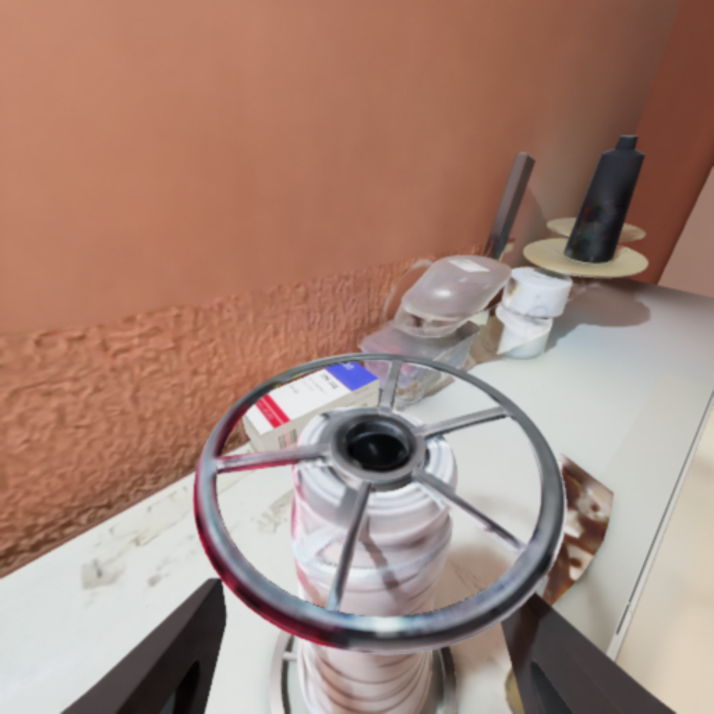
Distance of the cream thread stand located at x=555, y=260 relative to point x=690, y=635, in millimetres? Leave out the unit.

326

Distance of the translucent plastic container located at x=452, y=286 relative to the white roll located at x=505, y=332, in millimetres? Leave out the unit.

128

Distance of point x=303, y=548 relative to the black thread cone located at x=611, y=204, in millimetres? Leave out the unit.

410

